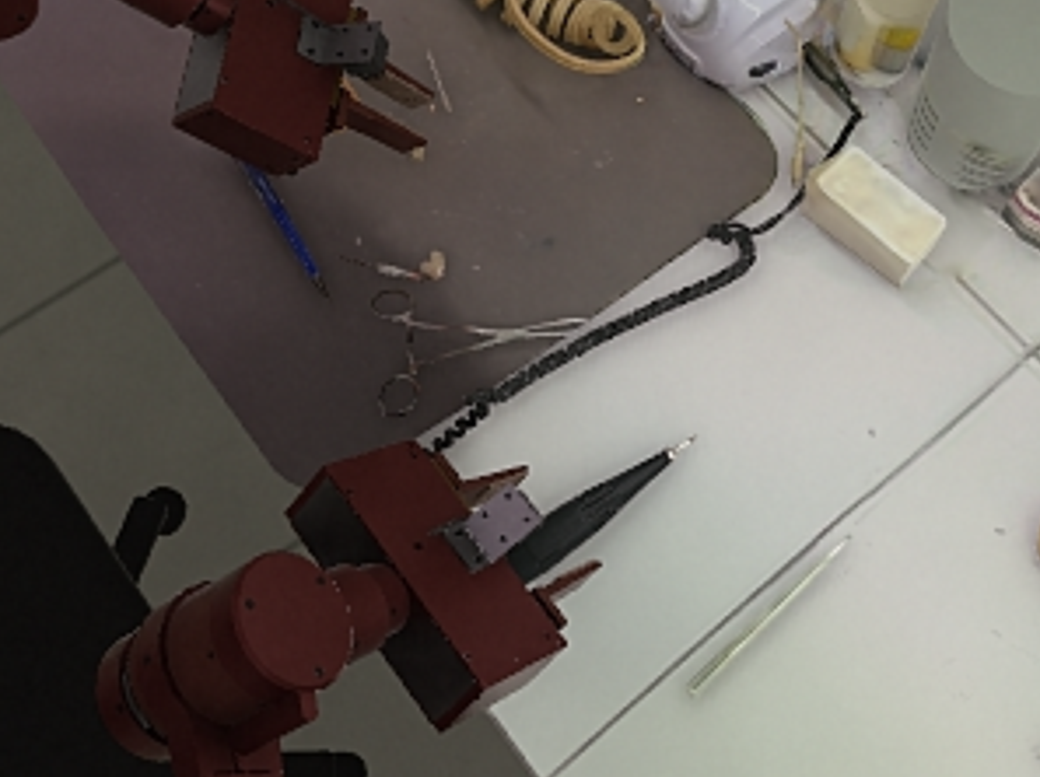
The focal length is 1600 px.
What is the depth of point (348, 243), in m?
1.035
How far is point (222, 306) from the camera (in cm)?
101.7
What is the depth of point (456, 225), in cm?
104.3
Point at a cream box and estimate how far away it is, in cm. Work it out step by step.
Position in the image: (863, 222)
Opposite edges: (814, 168), (924, 256)
Size in pixels = √((924 - 814)² + (256 - 168)²) = 141 px
True size ≈ 9.0 cm
Distance = focal length × true size / size in pixels = 1600 × 9.0 / 141 = 102.1 cm
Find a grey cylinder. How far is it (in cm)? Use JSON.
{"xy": [1034, 29], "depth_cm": 95.5}
